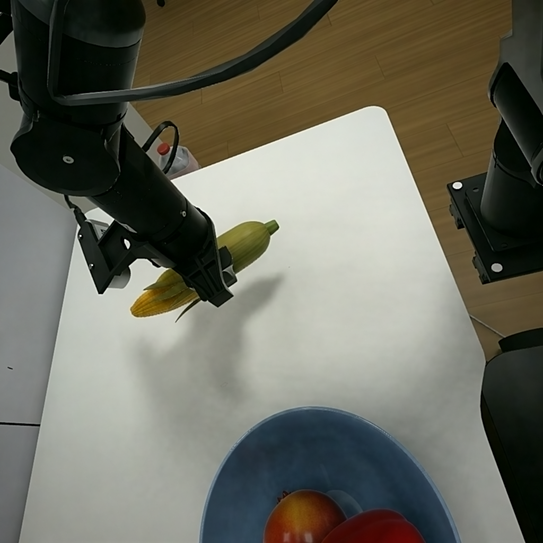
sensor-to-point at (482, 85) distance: 1401 mm
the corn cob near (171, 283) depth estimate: 396 mm
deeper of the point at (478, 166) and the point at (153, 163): the point at (478, 166)
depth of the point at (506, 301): 1048 mm
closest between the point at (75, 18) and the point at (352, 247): the point at (75, 18)
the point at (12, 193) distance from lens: 583 mm
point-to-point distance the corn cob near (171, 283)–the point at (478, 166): 1283 mm
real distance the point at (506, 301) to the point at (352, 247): 846 mm
